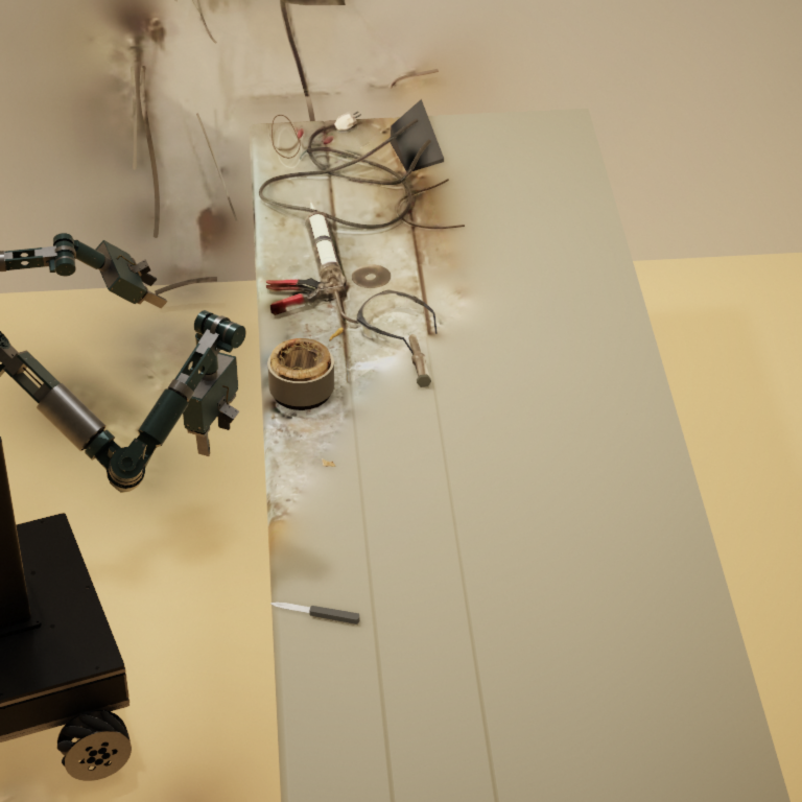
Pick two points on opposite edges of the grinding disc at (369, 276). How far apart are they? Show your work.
Actual size ~ 8.8 cm
Edge pixels: (352, 276), (390, 276)
Size in pixels = 390 - 352 = 38 px
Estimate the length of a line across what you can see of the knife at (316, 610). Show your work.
Actual size ~ 17.7 cm
Edge pixels: (271, 602), (360, 619)
Size in pixels = sqrt((360 - 271)**2 + (619 - 602)**2) = 91 px
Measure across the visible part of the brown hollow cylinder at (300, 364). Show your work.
Actual size ~ 15.8 cm
Edge pixels: (300, 338), (300, 410)
Size in pixels = 410 - 338 = 72 px
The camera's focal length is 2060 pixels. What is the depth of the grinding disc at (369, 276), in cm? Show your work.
Depth = focal length * actual size / size in pixels = 2060 * 8.8 / 38 = 477.1 cm
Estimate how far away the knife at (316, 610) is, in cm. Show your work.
Depth = focal length * actual size / size in pixels = 2060 * 17.7 / 91 = 400.7 cm
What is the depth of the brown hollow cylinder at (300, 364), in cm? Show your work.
Depth = focal length * actual size / size in pixels = 2060 * 15.8 / 72 = 452.1 cm
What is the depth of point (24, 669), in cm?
459.0
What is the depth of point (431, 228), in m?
4.931
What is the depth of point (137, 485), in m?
3.767
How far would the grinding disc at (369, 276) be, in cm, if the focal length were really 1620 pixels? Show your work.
Depth = focal length * actual size / size in pixels = 1620 * 8.8 / 38 = 375.2 cm
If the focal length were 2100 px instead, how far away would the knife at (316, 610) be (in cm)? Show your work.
Depth = focal length * actual size / size in pixels = 2100 * 17.7 / 91 = 408.5 cm
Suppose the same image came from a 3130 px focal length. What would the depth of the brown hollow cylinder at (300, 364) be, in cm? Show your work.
Depth = focal length * actual size / size in pixels = 3130 * 15.8 / 72 = 686.9 cm
